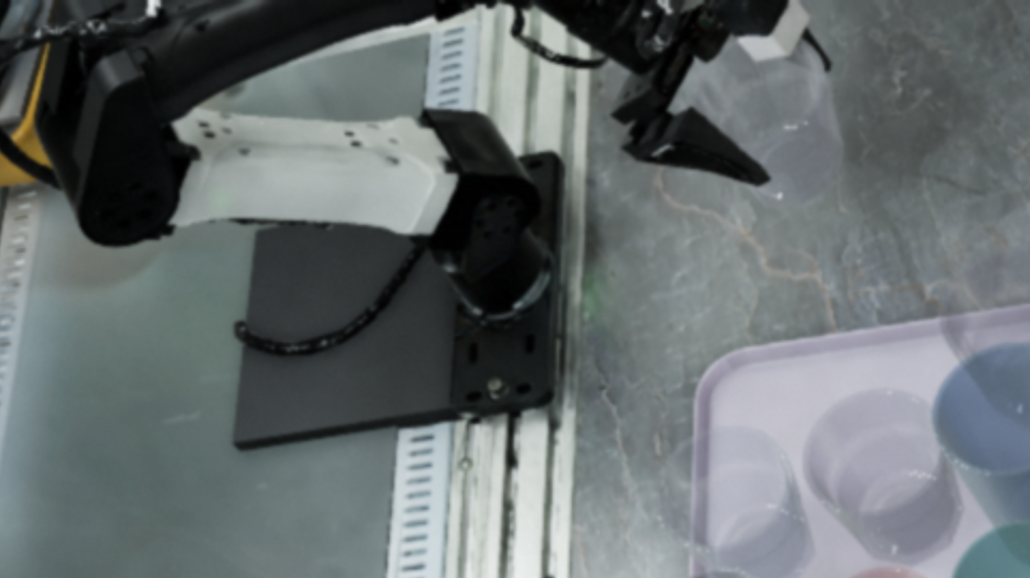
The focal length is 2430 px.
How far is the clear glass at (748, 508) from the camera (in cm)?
142.9
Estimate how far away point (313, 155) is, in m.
1.495
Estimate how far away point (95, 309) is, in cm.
186.6
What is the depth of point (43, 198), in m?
1.948
